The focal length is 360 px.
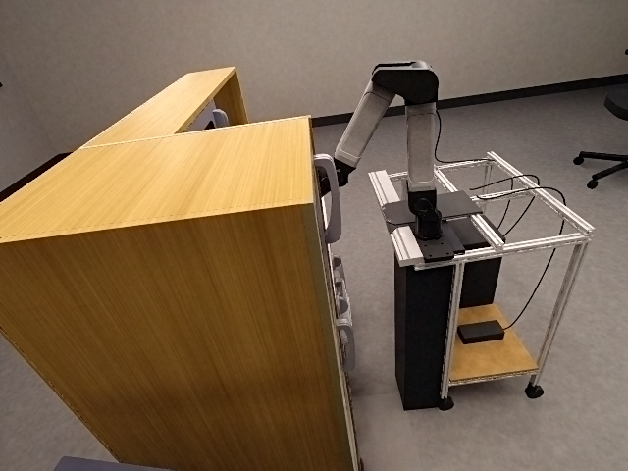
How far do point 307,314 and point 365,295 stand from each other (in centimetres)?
134.5

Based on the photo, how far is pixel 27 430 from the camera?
1.367 meters

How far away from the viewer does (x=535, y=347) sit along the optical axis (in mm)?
1375

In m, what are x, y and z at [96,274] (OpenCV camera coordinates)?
(-0.227, 0.040, 0.375)

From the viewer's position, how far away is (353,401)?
1.291 meters

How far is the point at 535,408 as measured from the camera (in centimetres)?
118.9

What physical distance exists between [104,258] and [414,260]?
0.663 meters

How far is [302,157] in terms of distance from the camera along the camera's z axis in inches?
17.01

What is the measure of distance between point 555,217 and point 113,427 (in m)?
2.285

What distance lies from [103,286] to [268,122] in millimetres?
340

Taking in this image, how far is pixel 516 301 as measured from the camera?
157.3 centimetres

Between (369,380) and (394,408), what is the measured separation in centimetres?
13.9

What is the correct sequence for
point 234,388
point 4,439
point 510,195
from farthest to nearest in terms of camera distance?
point 4,439 → point 510,195 → point 234,388

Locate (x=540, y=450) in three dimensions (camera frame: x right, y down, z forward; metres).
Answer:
(0.683, 0.651, 1.085)

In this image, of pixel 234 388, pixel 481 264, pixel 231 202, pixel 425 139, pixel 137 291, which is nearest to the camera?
pixel 231 202

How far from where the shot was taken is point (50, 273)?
1.223ft

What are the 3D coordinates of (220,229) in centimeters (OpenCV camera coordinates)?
(-9.1, -0.6, 34.9)

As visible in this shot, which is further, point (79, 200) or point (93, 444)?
point (93, 444)

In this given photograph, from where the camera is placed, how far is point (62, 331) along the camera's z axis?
0.421 metres

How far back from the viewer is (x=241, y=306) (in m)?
0.407

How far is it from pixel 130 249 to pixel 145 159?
19.4cm

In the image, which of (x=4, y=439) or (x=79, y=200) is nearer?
(x=79, y=200)

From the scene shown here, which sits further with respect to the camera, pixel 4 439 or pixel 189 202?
pixel 4 439
